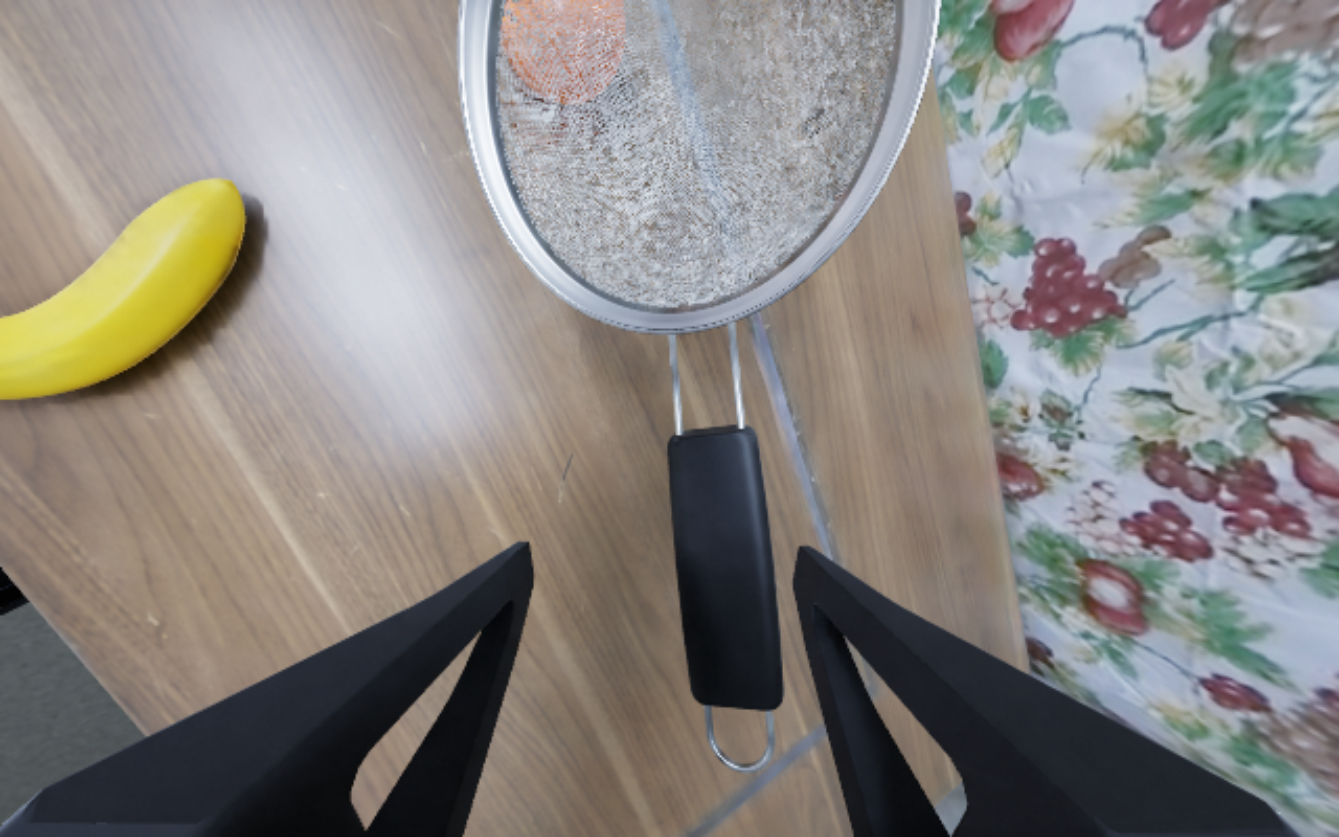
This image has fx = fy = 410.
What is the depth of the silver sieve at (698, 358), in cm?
14.3
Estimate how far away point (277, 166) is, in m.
0.234
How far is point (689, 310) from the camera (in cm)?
14.2
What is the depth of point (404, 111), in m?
0.252
